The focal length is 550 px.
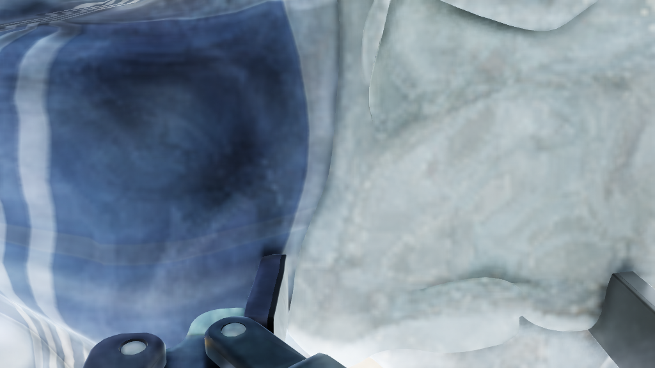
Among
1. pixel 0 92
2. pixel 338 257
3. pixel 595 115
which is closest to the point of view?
pixel 0 92

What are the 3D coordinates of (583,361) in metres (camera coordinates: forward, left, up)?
(0.159, -0.074, -0.051)

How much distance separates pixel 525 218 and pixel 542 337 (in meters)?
0.043

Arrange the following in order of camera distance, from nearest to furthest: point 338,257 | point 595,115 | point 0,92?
1. point 0,92
2. point 595,115
3. point 338,257

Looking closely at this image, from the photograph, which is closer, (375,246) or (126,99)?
(126,99)

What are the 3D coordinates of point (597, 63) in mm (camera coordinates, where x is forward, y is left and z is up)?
(124, -61, 27)

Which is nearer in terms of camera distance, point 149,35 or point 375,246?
point 149,35

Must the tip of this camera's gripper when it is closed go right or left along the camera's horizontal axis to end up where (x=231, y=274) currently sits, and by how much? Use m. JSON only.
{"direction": "left", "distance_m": 0.057}

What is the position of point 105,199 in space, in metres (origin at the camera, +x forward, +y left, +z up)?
(0.122, 0.049, -0.003)

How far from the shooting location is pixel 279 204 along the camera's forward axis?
14.0 cm

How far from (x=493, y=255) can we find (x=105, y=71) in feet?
0.327

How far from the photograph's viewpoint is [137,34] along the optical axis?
4.47 inches

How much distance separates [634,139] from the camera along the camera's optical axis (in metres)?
0.131

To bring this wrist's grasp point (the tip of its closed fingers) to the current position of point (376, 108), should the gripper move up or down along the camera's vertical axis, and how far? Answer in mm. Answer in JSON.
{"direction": "up", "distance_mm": 44}

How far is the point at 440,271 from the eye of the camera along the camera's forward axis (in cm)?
14.2

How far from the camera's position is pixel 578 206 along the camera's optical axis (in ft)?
0.442

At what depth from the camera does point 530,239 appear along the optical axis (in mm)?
138

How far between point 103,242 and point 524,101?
10.2 centimetres

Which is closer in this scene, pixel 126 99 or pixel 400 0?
pixel 126 99

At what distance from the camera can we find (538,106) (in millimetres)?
127

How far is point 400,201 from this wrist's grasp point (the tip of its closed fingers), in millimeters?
40

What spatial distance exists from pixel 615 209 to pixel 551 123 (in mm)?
29

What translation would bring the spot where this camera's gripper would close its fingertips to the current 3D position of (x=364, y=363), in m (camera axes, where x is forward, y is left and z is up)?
(0.064, 0.015, -0.051)

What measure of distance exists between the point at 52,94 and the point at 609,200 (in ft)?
0.418

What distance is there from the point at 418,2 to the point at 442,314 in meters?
0.078

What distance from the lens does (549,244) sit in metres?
0.139

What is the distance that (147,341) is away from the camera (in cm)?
10.7
